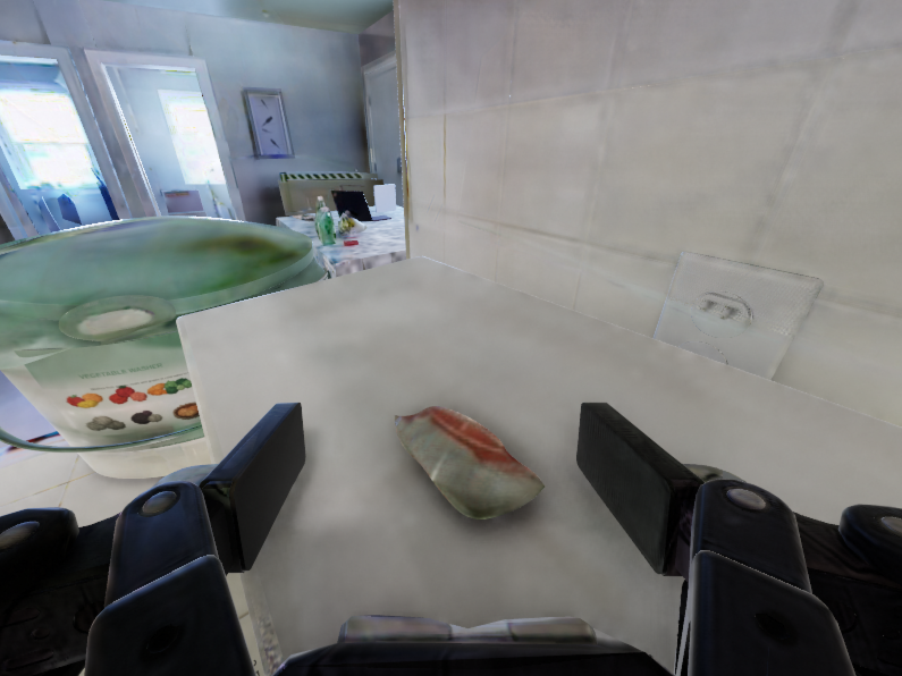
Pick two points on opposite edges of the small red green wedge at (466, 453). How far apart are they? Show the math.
Actual span ≈ 2.6 cm
Opposite edges: (435, 485), (489, 431)
Apparent span = √((489 − 435)² + (485 − 431)²) = 76 px
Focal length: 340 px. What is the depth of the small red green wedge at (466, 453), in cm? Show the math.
Distance from the camera = focal length × actual span ÷ apparent span = 340 × 2.6 ÷ 76 = 11.6 cm
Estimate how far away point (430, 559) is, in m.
0.093
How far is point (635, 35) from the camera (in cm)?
22.9
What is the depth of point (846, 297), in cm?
18.0
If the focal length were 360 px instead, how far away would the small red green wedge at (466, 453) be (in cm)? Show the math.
Distance from the camera = focal length × actual span ÷ apparent span = 360 × 2.6 ÷ 76 = 12.3 cm
